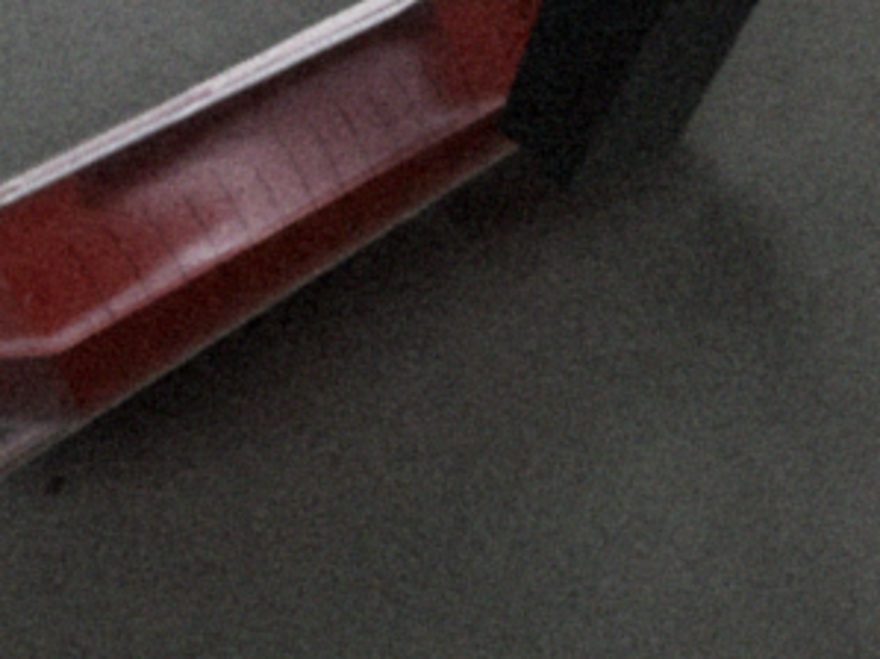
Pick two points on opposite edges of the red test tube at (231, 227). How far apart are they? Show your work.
True span ≈ 2.6 cm
Opposite edges: (166, 97), (270, 305)
Span in the image = sqrt((270 - 166)^2 + (305 - 97)^2) = 233 px
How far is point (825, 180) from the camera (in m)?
0.176
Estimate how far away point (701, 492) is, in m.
0.136
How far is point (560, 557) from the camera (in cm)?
12.9
